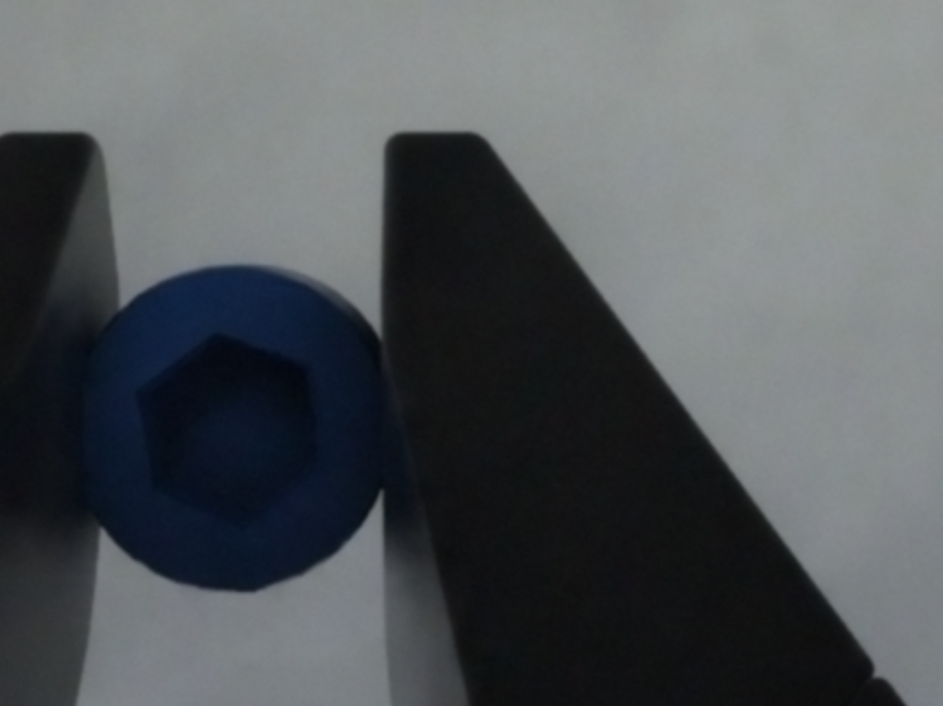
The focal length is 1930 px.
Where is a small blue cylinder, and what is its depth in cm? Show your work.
Pixel: (194, 406)
Edge pixels: (232, 265), (232, 591)
Span in the image = 591 - 265 = 326 px
Actual span ≈ 1.3 cm
Depth = focal length * actual span / span in the image = 1930 * 1.3 / 326 = 7.7 cm
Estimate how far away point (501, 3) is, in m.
0.15
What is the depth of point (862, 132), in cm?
14.6
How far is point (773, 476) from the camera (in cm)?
14.4
